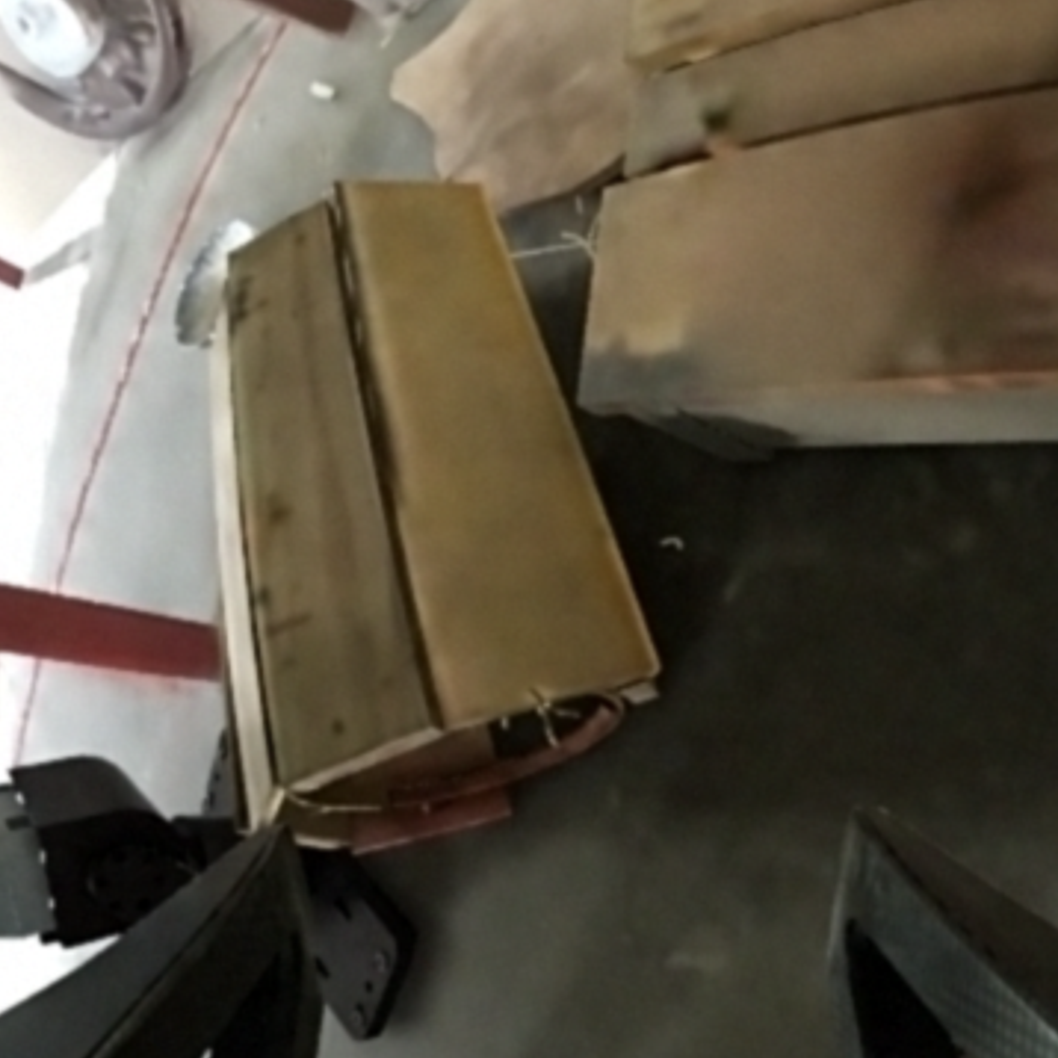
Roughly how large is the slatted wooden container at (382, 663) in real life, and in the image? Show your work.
Actual size ≈ 25.8 cm
Edge pixels: (404, 180), (451, 829)
Apparent size = √((451 - 404)² + (829 - 180)²) = 651 px
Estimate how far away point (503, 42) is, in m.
0.437
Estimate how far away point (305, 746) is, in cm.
23.7
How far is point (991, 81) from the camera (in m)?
0.189
